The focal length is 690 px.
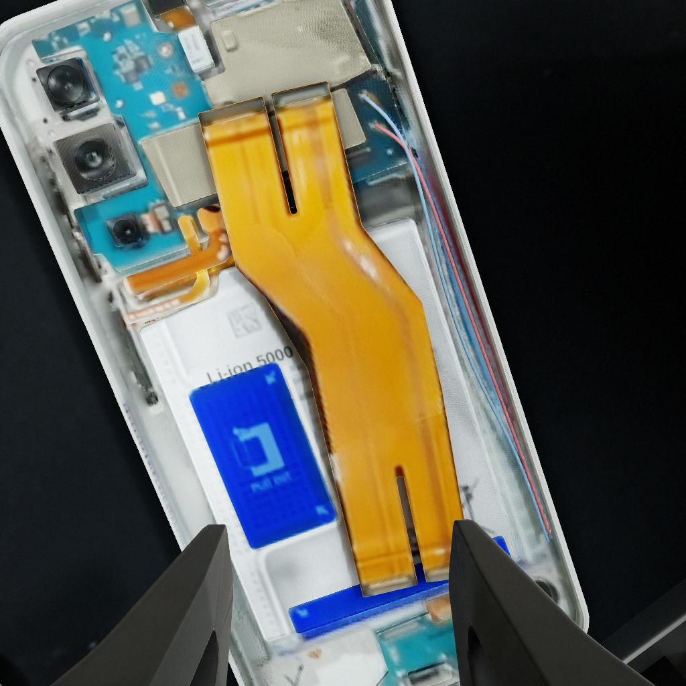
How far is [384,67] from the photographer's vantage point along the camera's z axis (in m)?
0.134

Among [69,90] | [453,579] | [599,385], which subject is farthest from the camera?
[599,385]

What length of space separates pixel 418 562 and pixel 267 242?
7.5 centimetres

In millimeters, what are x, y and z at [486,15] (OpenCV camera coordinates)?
(29, -66, 138)

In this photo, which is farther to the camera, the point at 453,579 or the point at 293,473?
the point at 293,473

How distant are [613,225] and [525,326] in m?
0.028

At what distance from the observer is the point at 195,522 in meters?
0.147

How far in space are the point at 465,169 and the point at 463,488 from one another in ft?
0.219

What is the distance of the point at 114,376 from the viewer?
5.46 inches

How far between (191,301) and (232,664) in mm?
79

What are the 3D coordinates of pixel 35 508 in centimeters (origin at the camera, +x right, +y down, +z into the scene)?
(-6.7, 3.6, 15.0)

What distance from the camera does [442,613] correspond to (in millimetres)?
151

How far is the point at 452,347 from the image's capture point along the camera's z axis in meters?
0.142

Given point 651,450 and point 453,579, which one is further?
point 651,450

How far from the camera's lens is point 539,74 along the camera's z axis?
0.141 meters

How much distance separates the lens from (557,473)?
155 mm

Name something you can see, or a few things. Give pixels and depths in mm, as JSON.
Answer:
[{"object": "orange flex cable", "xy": [335, 305], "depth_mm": 136}]

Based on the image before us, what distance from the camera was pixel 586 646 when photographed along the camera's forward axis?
0.225 ft
